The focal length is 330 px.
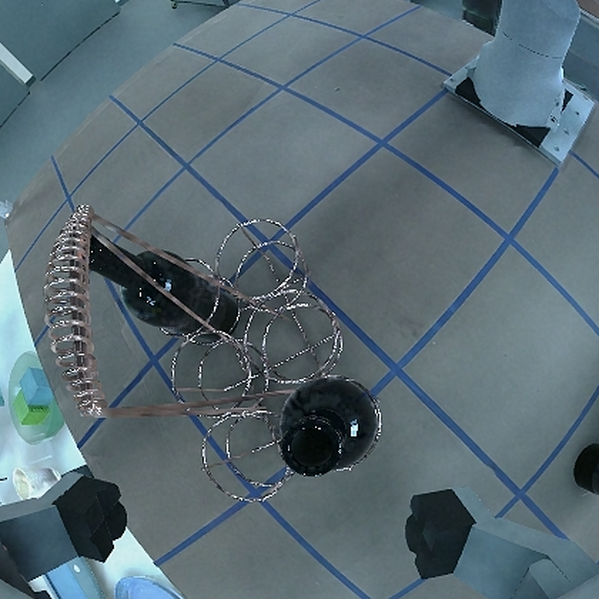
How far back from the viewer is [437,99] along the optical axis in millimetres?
460

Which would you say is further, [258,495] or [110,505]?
[258,495]

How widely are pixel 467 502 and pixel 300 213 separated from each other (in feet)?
1.412

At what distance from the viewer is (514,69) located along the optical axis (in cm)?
31.1

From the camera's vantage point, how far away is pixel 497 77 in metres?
0.349

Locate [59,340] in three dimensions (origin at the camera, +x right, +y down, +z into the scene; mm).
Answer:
(-83, 15, 92)

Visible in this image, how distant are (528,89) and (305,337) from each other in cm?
48.6

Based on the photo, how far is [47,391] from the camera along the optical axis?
1.751 ft

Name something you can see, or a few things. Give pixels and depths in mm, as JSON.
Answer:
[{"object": "green block", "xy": [29, 418], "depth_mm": 505}, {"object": "black wine bottle", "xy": [327, 431], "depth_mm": 133}, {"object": "copper wire rack", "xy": [82, 211], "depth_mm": 123}]

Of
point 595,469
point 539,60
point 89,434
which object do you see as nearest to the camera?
point 595,469

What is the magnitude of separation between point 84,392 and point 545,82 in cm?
58.8

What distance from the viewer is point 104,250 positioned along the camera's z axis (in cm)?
20.0

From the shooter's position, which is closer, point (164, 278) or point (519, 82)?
point (164, 278)

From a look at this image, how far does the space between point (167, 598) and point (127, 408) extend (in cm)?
64.2

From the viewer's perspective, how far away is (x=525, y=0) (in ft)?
0.674

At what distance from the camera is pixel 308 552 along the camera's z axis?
334 mm

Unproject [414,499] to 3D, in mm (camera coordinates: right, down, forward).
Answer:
(29, 50, 67)

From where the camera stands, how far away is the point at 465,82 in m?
0.423
